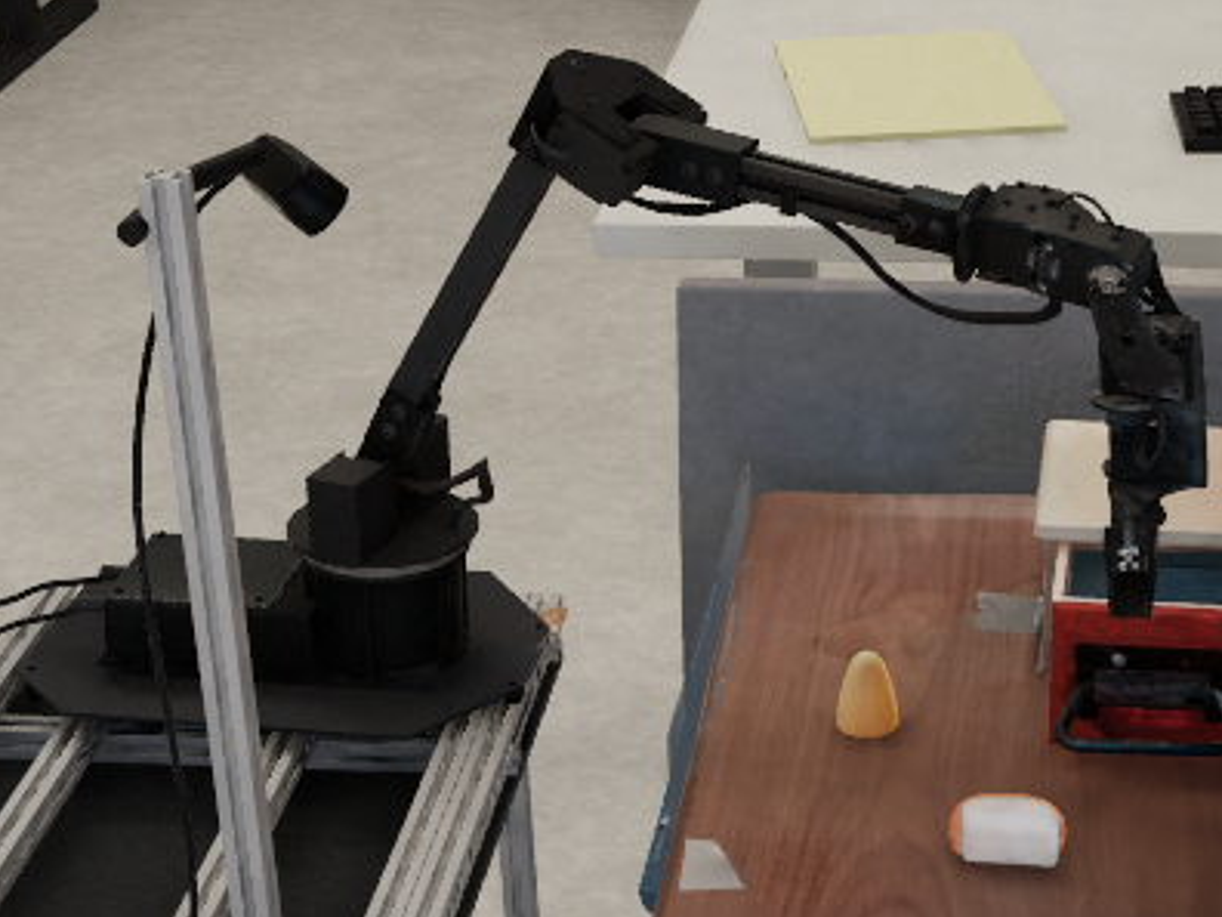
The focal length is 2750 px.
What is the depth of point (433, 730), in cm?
154.1
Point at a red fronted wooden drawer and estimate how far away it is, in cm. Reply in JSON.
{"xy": [1167, 662], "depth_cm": 147.4}
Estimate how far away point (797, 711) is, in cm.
154.4
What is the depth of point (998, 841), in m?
1.391
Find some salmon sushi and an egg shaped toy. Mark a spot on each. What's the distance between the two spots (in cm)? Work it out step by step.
Salmon sushi: at (1019, 816), depth ≈ 138.6 cm
Egg shaped toy: at (868, 686), depth ≈ 150.7 cm
Offset across the image ≈ 9.4 cm
Depth offset = 150.7 - 138.6 = 12.1 cm
Straight-line distance = sqrt(offset across the image^2 + depth offset^2) = sqrt(9.4^2 + 12.1^2) = 15.3 cm
